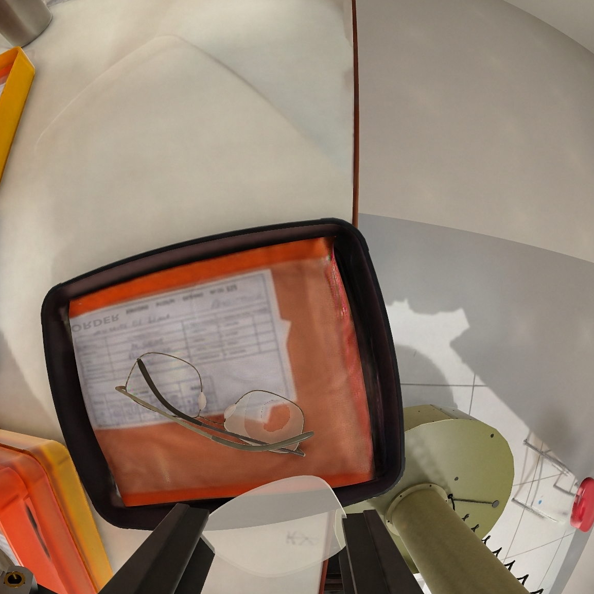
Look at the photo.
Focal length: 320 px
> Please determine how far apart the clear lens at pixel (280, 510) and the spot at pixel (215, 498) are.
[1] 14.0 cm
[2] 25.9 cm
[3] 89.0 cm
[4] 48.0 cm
[1] 14.0 cm
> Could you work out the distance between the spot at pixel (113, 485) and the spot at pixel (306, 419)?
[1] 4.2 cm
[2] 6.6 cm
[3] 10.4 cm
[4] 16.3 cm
[4] 16.3 cm
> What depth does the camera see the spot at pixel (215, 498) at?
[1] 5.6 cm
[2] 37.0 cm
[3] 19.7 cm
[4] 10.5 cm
[3] 19.7 cm
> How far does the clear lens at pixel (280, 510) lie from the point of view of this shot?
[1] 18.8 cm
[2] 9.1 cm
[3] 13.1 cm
[2] 9.1 cm
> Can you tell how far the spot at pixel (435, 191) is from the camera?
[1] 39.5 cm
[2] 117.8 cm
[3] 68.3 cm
[2] 117.8 cm
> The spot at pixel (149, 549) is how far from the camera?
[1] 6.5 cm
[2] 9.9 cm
[1] 6.5 cm
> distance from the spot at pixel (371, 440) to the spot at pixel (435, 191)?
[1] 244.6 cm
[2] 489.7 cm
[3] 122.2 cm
[3] 122.2 cm
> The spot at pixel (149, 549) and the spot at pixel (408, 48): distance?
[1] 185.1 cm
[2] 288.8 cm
[1] 185.1 cm
